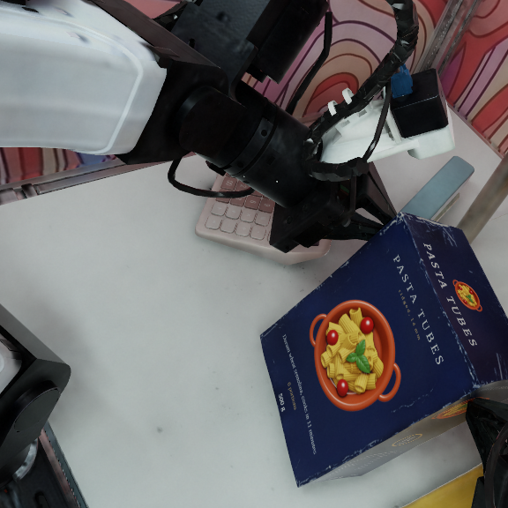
### Check whether the width of the blue pasta box is under 40 centimetres.
[a] No [b] Yes
b

### Tell me the distance between the camera and the blue pasta box.
[a] 45.2 centimetres [b] 69.2 centimetres
a

